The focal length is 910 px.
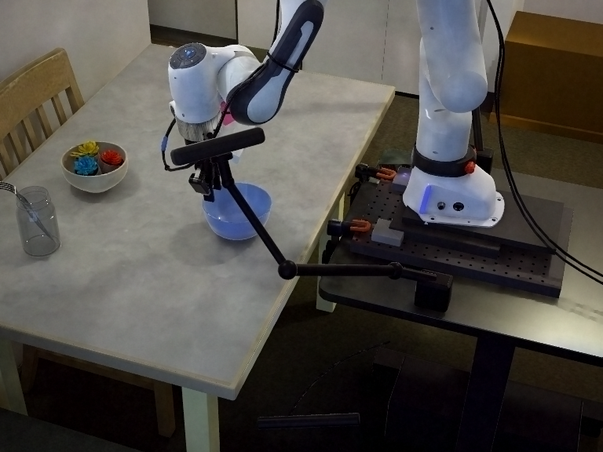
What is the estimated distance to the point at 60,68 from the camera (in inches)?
93.13

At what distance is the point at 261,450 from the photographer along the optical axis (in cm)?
245.9

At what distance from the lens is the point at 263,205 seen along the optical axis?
2.00 m

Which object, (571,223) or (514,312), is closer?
(514,312)

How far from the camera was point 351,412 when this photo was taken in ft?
8.45

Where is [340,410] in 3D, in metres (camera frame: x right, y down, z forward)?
(0.110, 0.525, 2.579)

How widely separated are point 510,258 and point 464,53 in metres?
0.47

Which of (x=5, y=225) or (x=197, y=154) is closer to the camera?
(x=197, y=154)

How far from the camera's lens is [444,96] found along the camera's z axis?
1747mm

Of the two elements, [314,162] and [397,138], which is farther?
[397,138]

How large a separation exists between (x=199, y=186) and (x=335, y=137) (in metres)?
0.60

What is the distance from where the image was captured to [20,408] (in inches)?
83.56

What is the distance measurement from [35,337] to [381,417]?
3.811ft

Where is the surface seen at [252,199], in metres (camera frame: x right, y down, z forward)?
(-0.109, -0.059, 2.023)

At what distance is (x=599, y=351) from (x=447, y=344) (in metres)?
1.06

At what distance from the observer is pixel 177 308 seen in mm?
1790

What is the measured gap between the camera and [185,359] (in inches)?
66.19
